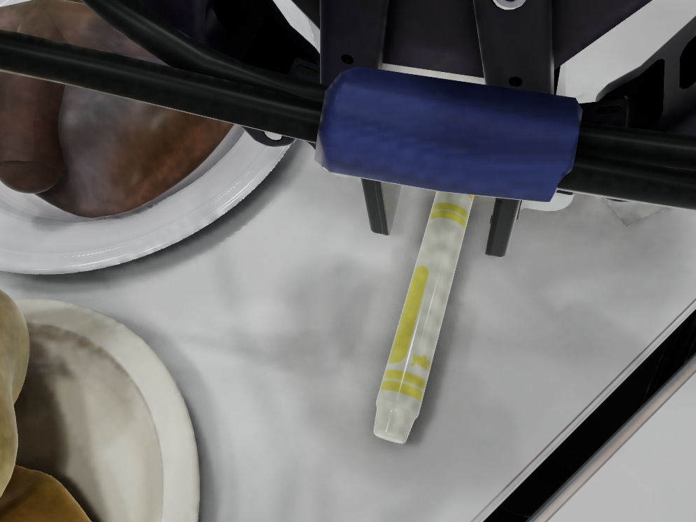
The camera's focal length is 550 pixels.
**Question:** From this vantage point, how far off is the yellow writing implement near 415,353 (inches)? Leave out the unit.
**Answer:** 7.1

**Question:** Determine whether pixel 489,187 is positioned farther from the camera than pixel 555,58. (Y/N)
**Answer:** N

**Question:** How far into the scene is pixel 79,252, counting from the camera (inches)? Leave out the unit.
**Answer:** 8.5

